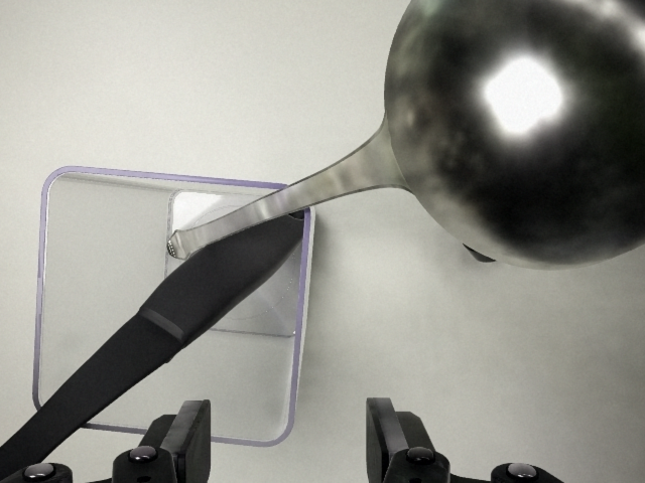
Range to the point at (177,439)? 141 mm from the camera.
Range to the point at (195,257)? 314 mm from the camera.
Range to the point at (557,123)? 129 mm from the camera.
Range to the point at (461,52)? 136 mm from the camera.
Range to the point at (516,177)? 136 mm from the camera.
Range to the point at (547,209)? 138 mm from the camera.
